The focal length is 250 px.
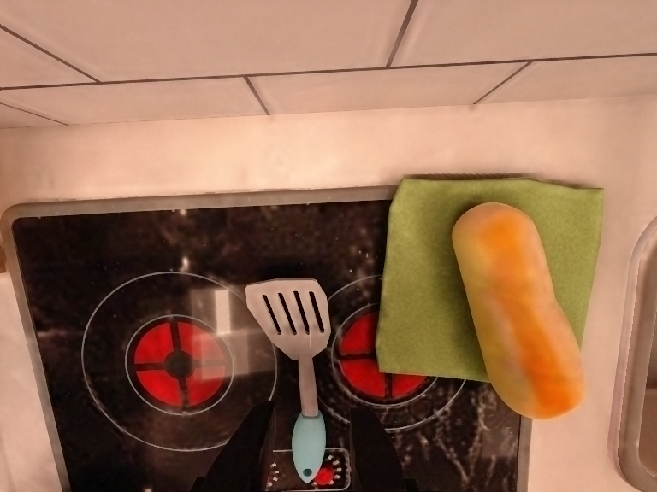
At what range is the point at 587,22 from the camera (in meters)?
0.068

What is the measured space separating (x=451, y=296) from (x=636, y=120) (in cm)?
12.6

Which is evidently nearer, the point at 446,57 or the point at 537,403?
the point at 446,57

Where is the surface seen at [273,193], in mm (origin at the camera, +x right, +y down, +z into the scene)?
(-27, -26, 122)

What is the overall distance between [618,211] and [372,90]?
5.60 inches

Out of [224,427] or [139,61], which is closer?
[139,61]

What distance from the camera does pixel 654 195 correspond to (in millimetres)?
126

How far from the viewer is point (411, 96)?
107mm

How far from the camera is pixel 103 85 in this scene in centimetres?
8.7

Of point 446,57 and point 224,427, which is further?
point 224,427

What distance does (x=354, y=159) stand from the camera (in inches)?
4.88

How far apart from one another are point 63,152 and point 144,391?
0.437 ft

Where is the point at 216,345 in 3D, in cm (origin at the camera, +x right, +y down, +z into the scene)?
(-6.1, 5.4, 13.4)

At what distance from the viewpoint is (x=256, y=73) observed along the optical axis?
8.4 centimetres

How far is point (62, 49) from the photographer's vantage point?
0.068 metres

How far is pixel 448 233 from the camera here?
11.9cm

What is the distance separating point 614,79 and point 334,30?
0.398 ft

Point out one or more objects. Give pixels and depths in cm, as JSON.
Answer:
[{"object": "bread", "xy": [485, 254], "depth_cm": 9.6}, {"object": "grey spatula", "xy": [310, 431], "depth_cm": 13.2}]
